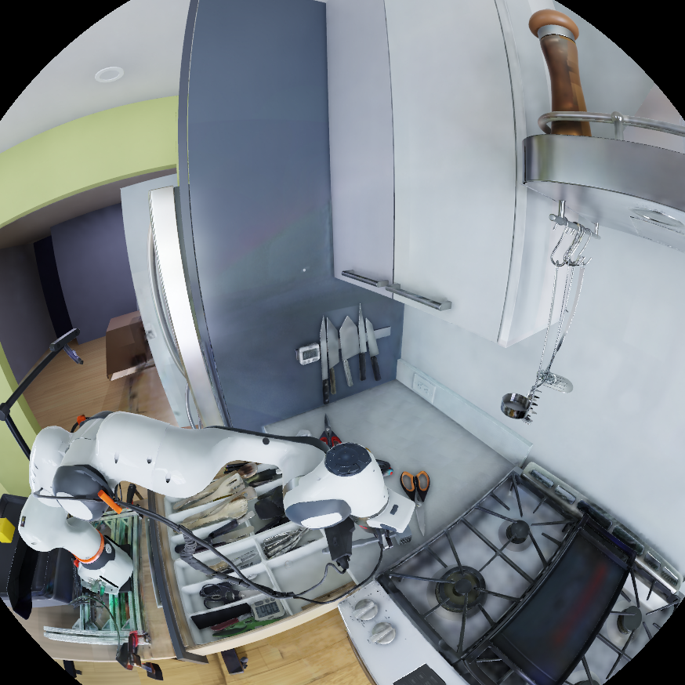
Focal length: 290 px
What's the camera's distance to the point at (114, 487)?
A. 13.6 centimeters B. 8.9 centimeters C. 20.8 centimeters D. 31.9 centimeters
D

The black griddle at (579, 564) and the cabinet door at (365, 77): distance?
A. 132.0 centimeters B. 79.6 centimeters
A

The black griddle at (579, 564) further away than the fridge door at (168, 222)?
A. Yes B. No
B

